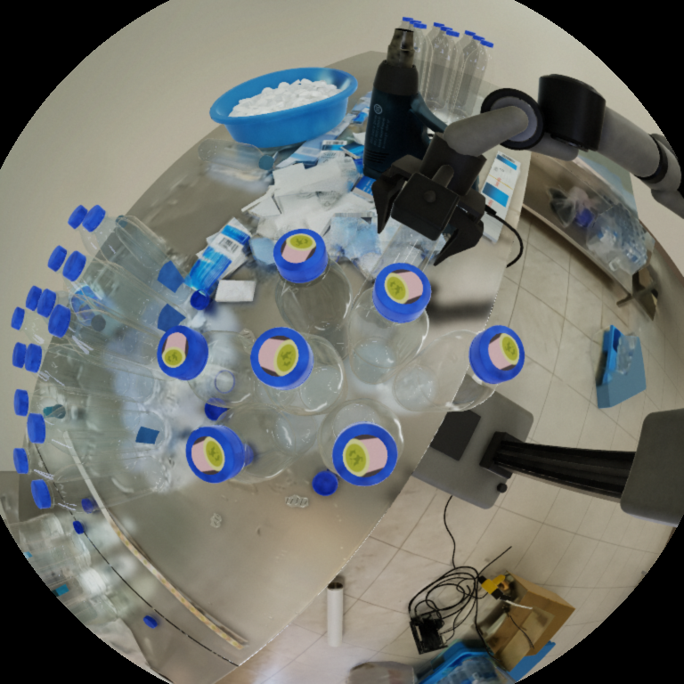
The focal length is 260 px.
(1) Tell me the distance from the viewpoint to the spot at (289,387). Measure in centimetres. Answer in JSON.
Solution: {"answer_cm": 11.8}
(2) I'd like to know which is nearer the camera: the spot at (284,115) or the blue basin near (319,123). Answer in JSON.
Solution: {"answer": "spot at (284,115)"}
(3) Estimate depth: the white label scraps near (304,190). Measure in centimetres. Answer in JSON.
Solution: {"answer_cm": 38.2}
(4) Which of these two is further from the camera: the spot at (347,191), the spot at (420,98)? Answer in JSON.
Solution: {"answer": "spot at (347,191)"}
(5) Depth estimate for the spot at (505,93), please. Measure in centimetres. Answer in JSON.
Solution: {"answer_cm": 11.3}
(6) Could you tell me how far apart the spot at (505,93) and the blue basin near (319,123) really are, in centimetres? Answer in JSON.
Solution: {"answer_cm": 40.9}
